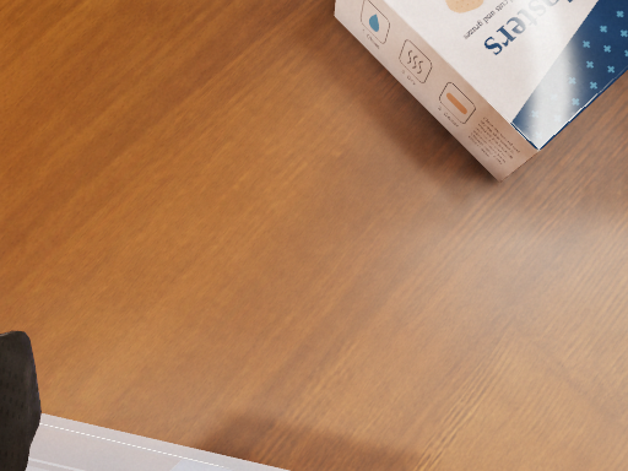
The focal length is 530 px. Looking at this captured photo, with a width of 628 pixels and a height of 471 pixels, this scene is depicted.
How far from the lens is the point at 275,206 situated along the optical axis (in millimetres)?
225

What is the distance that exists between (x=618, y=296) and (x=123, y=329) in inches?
8.10

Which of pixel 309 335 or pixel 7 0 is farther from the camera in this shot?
pixel 7 0

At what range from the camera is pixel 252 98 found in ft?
0.768

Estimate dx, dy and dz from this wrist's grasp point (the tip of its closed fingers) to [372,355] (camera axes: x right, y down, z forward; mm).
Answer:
(16, 28, 137)

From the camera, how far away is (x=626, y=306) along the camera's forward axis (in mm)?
220

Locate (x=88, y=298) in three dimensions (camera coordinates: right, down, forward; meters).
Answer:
(-0.092, 0.026, 0.216)

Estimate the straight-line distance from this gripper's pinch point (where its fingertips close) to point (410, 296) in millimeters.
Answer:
145

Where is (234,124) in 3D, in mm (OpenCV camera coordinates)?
(-35, -49, 232)

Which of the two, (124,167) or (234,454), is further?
(124,167)

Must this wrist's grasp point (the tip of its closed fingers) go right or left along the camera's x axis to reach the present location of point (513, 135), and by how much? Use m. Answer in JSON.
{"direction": "right", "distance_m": 0.067}

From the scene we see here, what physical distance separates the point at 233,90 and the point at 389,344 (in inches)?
5.10

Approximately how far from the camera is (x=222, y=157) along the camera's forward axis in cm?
22.9

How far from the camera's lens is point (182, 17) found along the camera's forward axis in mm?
241

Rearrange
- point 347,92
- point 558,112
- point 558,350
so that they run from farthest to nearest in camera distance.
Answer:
point 347,92, point 558,350, point 558,112

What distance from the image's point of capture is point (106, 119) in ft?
0.758

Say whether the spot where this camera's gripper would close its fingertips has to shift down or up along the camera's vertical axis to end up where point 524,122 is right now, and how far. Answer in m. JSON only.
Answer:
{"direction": "up", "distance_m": 0.063}

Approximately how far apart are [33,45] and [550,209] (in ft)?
0.788

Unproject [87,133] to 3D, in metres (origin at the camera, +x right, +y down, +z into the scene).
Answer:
(-0.099, -0.045, 0.230)

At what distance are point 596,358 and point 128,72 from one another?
235mm

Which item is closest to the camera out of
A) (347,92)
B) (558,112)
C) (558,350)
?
(558,112)

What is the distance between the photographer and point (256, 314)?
0.216 m

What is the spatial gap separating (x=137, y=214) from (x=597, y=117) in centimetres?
20.7

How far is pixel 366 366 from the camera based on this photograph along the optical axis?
0.213 m

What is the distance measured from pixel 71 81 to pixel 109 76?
1.7 centimetres

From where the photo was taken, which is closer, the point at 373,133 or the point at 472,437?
the point at 472,437

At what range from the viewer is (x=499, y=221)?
22.5cm
